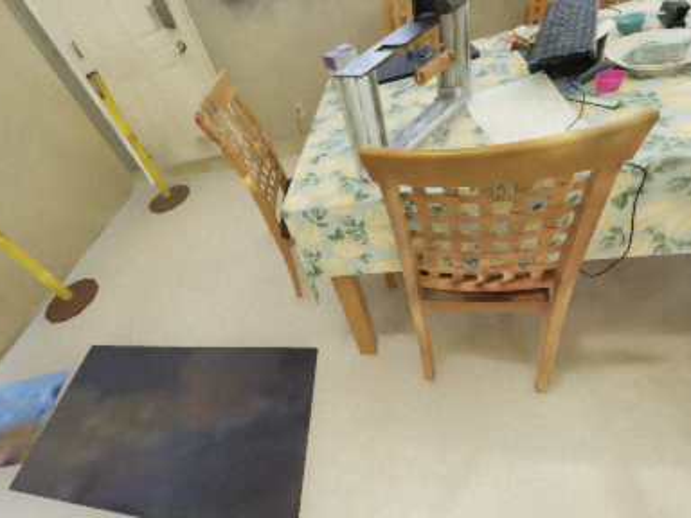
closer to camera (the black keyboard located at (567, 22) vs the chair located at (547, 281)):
the chair
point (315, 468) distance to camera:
1.21 metres
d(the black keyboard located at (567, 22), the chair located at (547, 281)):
0.73 metres
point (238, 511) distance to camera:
1.16 metres
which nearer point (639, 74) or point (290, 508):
point (639, 74)
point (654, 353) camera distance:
1.25 metres
